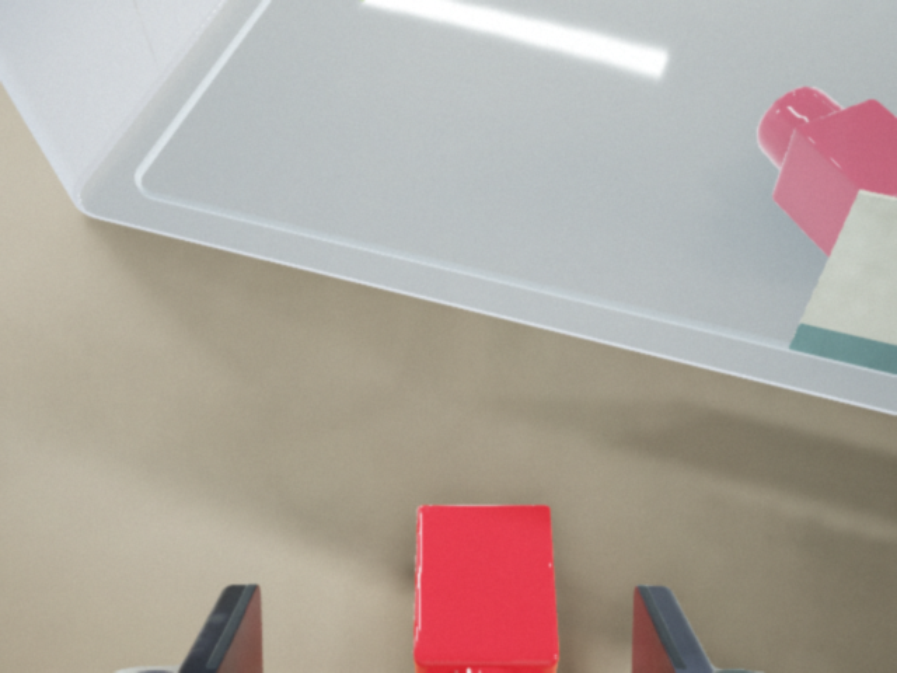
side offset from the jaws to the point at [477, 621] - right 0.007 meters
the point at [188, 454] ahead of fingertips along the approach axis - 0.103 meters
the point at [188, 454] lateral offset from the gripper axis - left 0.074 meters
gripper line to the point at [188, 454], vertical (wrist cam) - up 0.005 meters
approach-axis distance from fingertips to the point at [110, 572] - 0.079 meters
the point at [110, 572] lateral side vs the fingertips - left
fingertip advance needed to reach the point at [477, 621] - 0.035 meters
